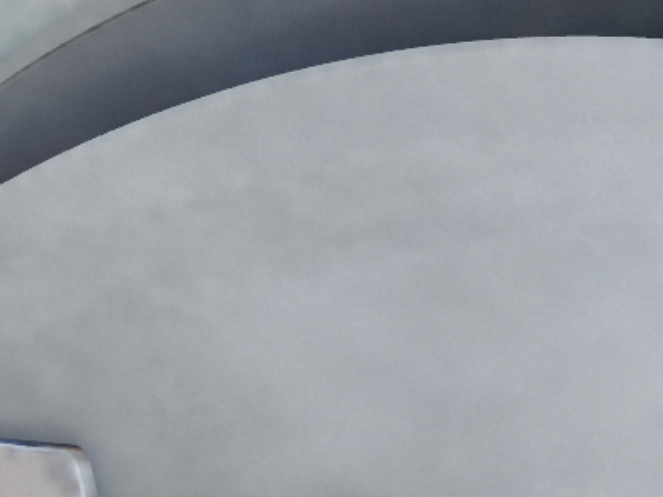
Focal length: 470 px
When the surface at [10, 4] and the surface at [386, 142] are compared by distance to the camera, the closer is the surface at [386, 142].
The surface at [480, 2] is farther from the camera than the surface at [251, 417] by 74 mm.
The surface at [460, 15] is at a depth of 194 mm.
The depth at the surface at [316, 80] is 108 mm.
The distance between the lens and the surface at [652, 190] is 93 mm.
Taking depth into account, the surface at [10, 4] and the surface at [652, 190] are 223 mm apart.
distance from the surface at [251, 417] to the surface at [316, 80] is roughly 82 mm
The actual distance between the surface at [460, 15] and the surface at [480, 2] is close to 13 mm.
